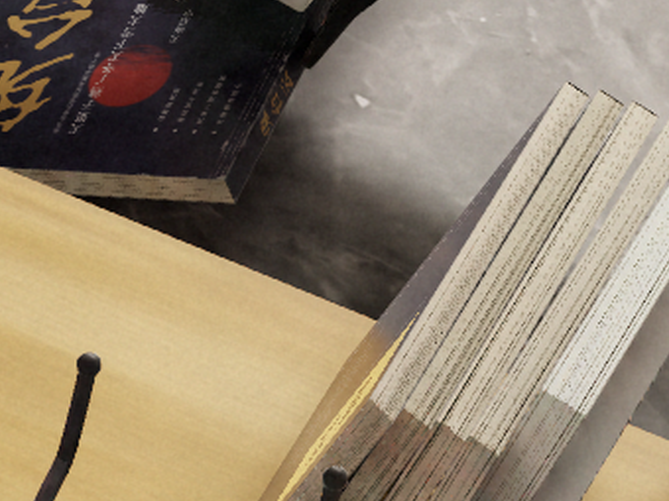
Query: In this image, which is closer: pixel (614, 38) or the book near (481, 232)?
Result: The book near (481, 232)
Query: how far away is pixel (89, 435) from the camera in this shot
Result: 1.78 m
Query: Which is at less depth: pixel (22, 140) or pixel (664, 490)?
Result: Pixel (664, 490)
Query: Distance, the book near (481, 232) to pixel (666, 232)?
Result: 0.06 m
